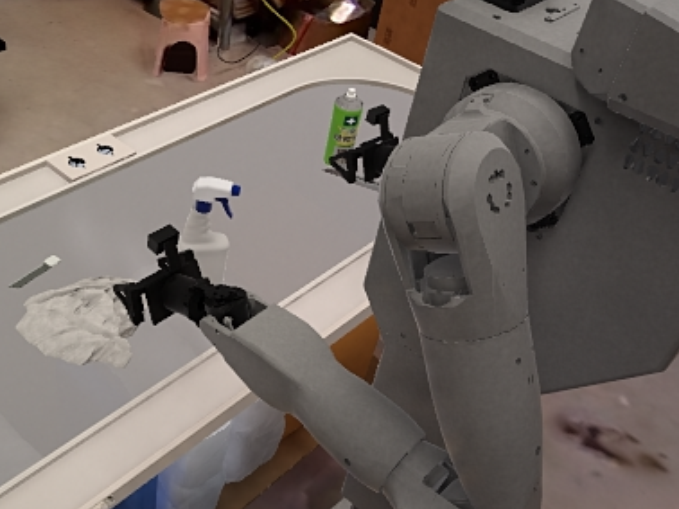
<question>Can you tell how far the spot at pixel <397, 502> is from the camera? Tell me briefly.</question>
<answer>99.1 centimetres, roughly.</answer>
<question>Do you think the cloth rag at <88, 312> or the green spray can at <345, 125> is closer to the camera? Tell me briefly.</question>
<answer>Going with the cloth rag.</answer>
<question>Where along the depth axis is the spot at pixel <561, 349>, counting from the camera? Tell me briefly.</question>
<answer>Its depth is about 100.4 centimetres.</answer>
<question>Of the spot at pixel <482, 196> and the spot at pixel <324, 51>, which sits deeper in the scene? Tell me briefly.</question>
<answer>The spot at pixel <324, 51>, it's more distant.</answer>
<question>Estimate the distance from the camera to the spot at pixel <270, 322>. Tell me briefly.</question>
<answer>It's 110.4 centimetres away.</answer>
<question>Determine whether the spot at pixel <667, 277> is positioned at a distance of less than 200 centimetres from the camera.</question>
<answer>yes</answer>
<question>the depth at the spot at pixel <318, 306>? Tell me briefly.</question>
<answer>Roughly 153.2 centimetres.</answer>
